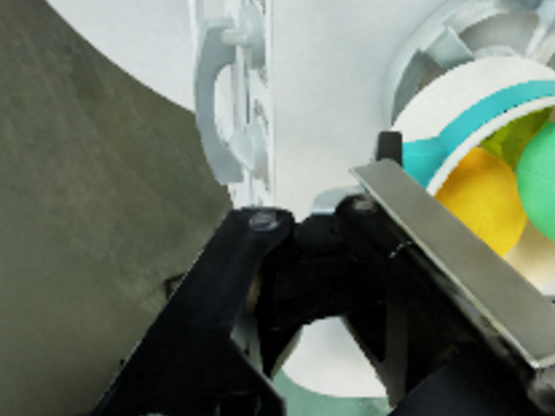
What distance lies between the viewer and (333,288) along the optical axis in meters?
0.119

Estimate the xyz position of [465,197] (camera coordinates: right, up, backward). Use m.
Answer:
(0.085, 0.005, -0.277)

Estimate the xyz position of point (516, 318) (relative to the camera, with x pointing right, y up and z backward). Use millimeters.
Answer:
(30, -14, -76)

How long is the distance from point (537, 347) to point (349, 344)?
1.260 ft

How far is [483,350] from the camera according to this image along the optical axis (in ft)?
0.256

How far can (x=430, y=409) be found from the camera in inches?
3.17

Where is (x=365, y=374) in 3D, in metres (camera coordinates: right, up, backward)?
(0.067, -0.121, -0.473)

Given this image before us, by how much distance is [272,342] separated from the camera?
12.4 centimetres

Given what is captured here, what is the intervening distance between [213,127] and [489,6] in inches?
8.51

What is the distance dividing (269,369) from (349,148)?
0.780ft

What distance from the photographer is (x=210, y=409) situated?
0.081 meters

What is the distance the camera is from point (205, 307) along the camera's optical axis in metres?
0.099

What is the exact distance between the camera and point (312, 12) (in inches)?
11.41

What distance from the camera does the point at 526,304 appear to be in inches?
3.08

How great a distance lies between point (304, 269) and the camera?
4.55 inches

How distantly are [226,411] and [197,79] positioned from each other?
35.9 centimetres
